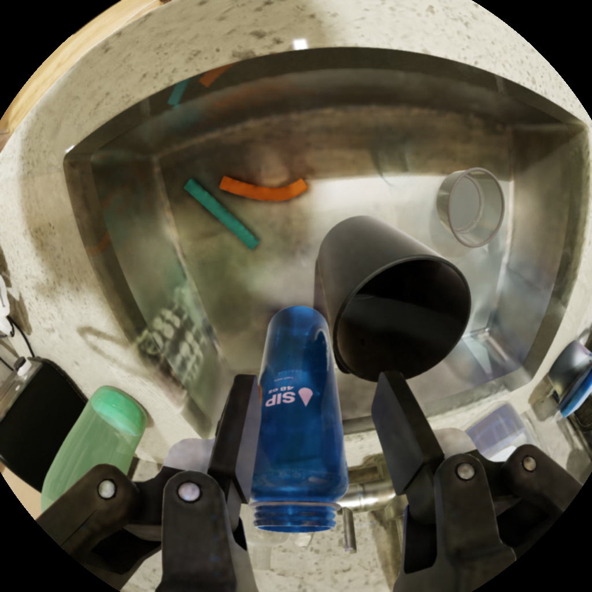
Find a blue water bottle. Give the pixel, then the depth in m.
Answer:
(303,489), 0.129 m

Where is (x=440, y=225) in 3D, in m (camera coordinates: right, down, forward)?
(0.203, -0.099, 0.281)

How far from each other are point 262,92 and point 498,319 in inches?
19.92

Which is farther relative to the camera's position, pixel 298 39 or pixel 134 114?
pixel 134 114

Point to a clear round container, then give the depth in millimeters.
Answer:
(466,218), 272 millimeters

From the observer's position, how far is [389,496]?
0.728ft

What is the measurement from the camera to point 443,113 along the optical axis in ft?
0.67

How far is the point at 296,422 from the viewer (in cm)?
17.3

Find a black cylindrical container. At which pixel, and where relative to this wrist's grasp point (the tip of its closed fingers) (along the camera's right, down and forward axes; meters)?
(370,273), offset (0.033, -0.046, 0.046)

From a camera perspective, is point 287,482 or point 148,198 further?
point 148,198

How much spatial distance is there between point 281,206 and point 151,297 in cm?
18.9

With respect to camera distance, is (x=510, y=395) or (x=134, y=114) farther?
(x=510, y=395)

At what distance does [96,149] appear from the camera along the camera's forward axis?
13.0cm

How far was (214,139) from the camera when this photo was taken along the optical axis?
23.3 cm

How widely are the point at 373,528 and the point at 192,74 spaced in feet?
1.77

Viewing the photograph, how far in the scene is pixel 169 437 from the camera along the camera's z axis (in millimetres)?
283

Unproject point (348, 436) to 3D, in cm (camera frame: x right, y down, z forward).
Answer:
(7.0, 18.7, 27.1)

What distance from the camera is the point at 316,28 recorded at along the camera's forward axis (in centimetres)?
7.4

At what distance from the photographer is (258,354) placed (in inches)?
15.45

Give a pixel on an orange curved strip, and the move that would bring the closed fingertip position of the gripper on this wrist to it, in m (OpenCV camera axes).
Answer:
(265,195), offset (-0.045, -0.153, 0.184)

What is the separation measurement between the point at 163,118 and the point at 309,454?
298mm

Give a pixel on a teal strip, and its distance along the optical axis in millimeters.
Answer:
[195, 192], 259 millimeters
